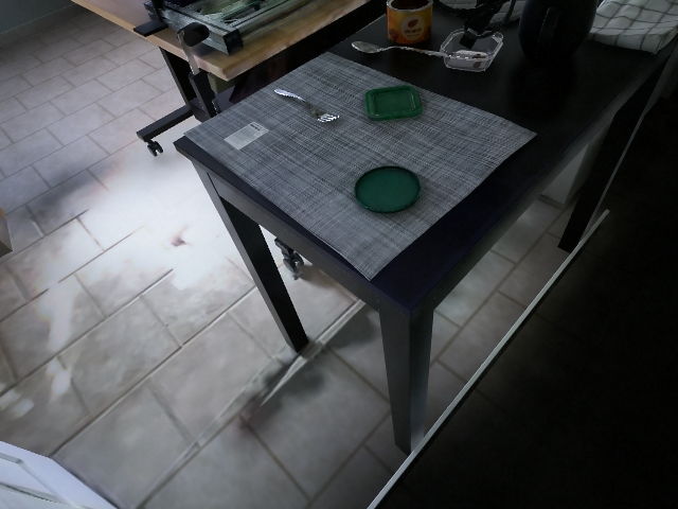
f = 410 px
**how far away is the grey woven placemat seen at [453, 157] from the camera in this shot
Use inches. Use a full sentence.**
Measured from the camera, the grey woven placemat seen at [453, 157] is 22.0 inches away.

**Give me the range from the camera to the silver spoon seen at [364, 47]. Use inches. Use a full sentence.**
The depth of the silver spoon seen at [364, 47] is 31.0 inches.

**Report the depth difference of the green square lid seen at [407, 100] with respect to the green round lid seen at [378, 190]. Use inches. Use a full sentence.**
Along the depth axis, the green square lid seen at [407, 100] lies beyond the green round lid seen at [378, 190] by 4.8 inches.

